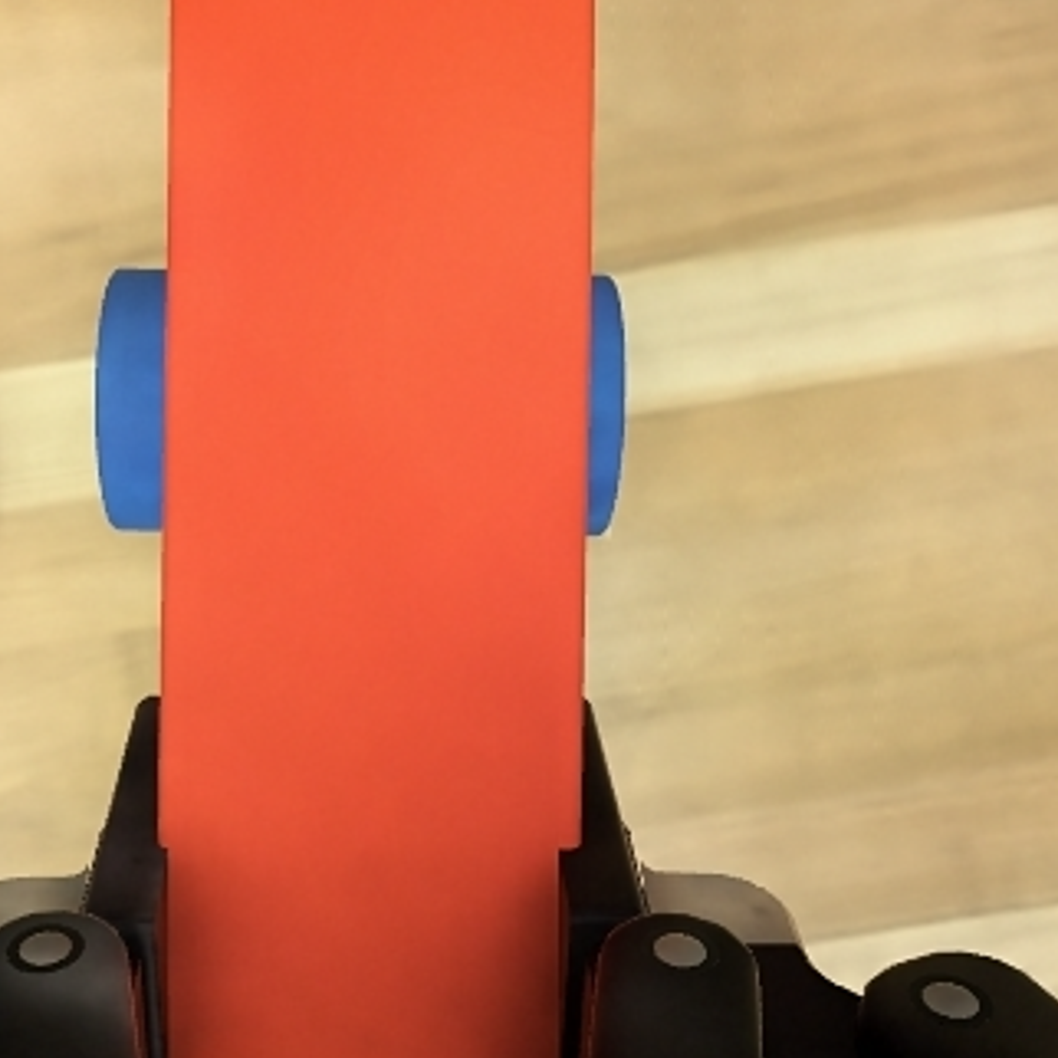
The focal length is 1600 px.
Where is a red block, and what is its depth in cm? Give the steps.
Position in the image: (310, 724)
Edge pixels: (161, 532), (584, 539)
Size in the image = √((584 − 161)² + (539 − 532)²) = 423 px
Real size ≈ 3.6 cm
Depth = focal length × real size ÷ size in the image = 1600 × 3.6 ÷ 423 = 13.6 cm
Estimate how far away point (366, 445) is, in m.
0.135
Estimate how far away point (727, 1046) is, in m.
0.111
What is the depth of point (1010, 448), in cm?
30.4
